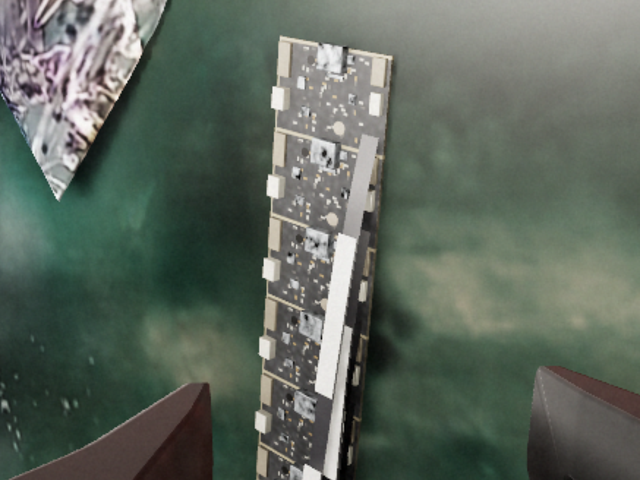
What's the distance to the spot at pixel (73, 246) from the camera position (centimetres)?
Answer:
Around 31.6 centimetres.
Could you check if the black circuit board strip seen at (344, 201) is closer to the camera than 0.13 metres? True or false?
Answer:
False.
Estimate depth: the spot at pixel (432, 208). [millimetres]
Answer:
Around 209 millimetres.
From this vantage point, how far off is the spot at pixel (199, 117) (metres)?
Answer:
Around 0.258 metres.
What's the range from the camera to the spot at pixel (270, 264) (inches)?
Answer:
Around 9.6 inches.
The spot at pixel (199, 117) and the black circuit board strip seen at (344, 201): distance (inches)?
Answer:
Around 2.2 inches.
